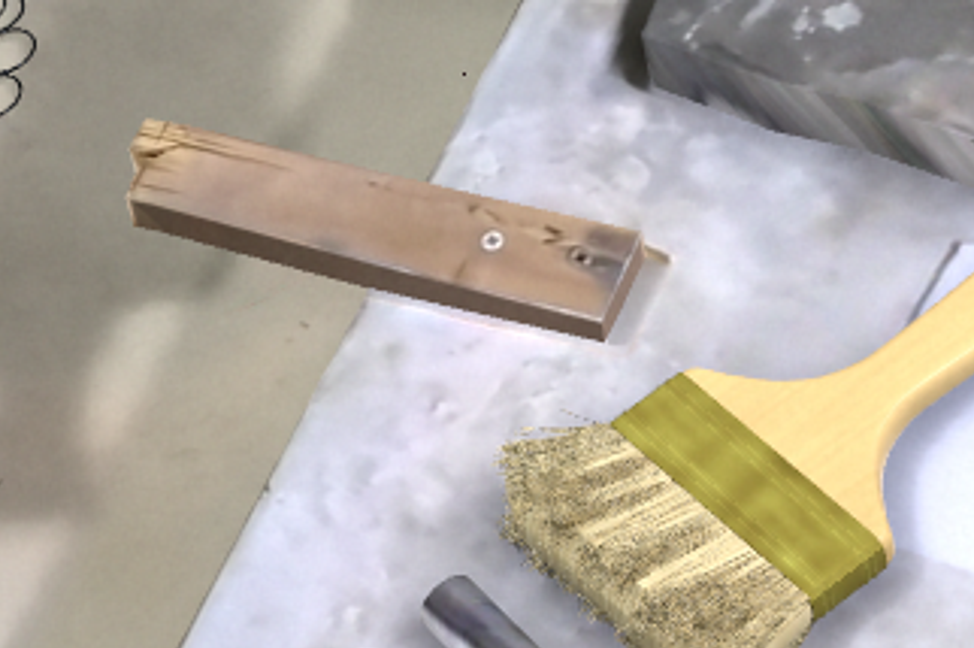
**Let me know the depth of the wooden block. In m, please. Tell me briefly.**
Maybe 1.33 m.

**Can I get the width of the wooden block? In m, please. Tell me briefly.**
I'd say 0.03 m.

**how far is it the wide flat brush at pixel (709, 531) to the wooden block at pixel (397, 255)
In m, please. Tell me briefly.**
It's about 0.13 m.

